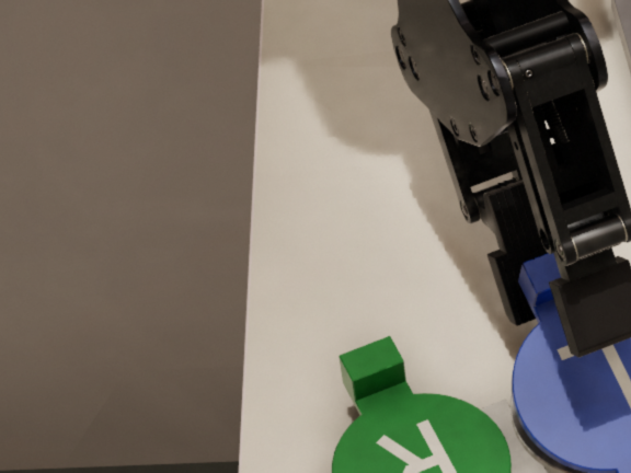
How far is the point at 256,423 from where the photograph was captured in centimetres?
73.9

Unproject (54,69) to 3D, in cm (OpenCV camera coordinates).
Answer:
(-12.5, -8.0, 138.0)

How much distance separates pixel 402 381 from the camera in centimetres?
72.2

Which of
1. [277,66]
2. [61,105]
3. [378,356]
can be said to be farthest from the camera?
[61,105]

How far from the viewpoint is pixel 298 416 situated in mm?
740

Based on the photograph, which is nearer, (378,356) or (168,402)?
(378,356)

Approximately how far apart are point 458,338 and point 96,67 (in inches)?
25.67

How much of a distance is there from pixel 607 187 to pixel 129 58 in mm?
733

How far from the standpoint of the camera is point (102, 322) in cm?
153.5

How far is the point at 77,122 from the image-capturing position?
4.623 ft

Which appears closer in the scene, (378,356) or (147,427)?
(378,356)

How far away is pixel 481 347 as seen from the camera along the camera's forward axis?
0.748 metres

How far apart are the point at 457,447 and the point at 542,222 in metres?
0.073

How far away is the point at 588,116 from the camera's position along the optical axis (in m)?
0.654

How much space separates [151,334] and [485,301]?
797 mm

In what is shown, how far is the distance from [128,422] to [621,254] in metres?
0.869

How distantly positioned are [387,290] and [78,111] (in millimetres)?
658

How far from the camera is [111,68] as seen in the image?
137.8 cm

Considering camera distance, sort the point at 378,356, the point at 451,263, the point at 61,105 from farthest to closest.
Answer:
the point at 61,105 → the point at 451,263 → the point at 378,356

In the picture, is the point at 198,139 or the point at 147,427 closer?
the point at 198,139

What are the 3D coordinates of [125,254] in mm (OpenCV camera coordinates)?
(-98, 9, 1489)

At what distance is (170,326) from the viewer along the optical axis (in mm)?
1537

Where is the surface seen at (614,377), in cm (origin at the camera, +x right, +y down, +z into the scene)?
(7.3, 3.5, 70.8)
